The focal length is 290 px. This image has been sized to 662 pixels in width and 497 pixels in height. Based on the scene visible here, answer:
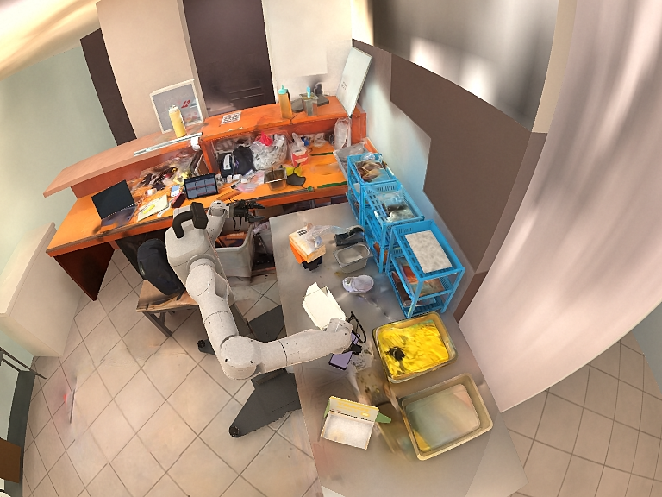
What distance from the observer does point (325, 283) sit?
1.408 meters

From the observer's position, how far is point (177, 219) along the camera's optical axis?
88.7cm

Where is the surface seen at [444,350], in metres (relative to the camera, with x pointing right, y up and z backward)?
(0.472, -0.426, -1.086)

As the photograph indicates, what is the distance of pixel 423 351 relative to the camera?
1.090 m

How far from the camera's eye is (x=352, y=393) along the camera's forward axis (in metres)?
1.031

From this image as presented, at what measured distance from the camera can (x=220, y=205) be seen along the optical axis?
148.8 cm

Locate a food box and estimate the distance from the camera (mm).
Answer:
[332,427], 939 mm

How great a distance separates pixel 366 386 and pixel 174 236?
0.928 meters

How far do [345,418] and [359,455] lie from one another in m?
0.156

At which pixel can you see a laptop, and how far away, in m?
[128, 217], 1.896 m

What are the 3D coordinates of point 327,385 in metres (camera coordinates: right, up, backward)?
(-0.015, -0.545, -1.061)

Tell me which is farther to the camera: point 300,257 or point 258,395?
point 258,395

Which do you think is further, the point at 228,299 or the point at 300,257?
the point at 300,257

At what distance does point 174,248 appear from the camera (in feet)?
2.956

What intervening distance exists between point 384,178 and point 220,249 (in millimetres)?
1338

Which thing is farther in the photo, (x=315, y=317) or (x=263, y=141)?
(x=263, y=141)

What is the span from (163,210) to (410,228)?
5.820 feet

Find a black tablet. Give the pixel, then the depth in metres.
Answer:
[202,184], 1.954 metres

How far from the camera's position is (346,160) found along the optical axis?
82.88 inches

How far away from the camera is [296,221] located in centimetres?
173.3

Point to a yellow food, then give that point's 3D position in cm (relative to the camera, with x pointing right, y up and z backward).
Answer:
(417, 351), at (35.6, -42.3, -109.7)

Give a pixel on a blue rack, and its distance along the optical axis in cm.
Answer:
(412,259), 111.3 cm
